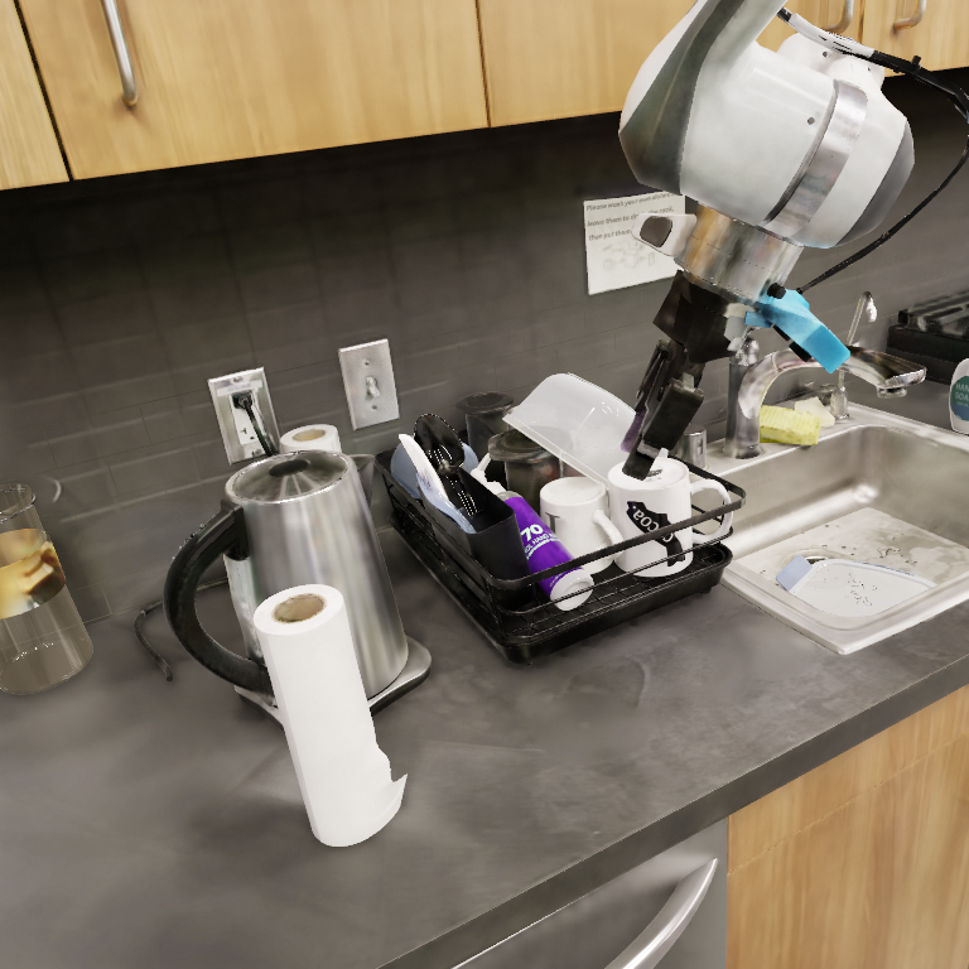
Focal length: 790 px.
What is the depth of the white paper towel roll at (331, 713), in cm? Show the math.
Real span: about 6.3 cm
Edge pixels: (283, 727), (366, 703)
Span in the image = sqrt((366 - 283)^2 + (727 - 703)^2) = 86 px
Depth = focal length * real span / span in the image = 790 * 6.3 / 86 = 57.9 cm
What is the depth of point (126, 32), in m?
0.56
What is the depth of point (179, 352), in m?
0.92
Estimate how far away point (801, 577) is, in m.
1.10
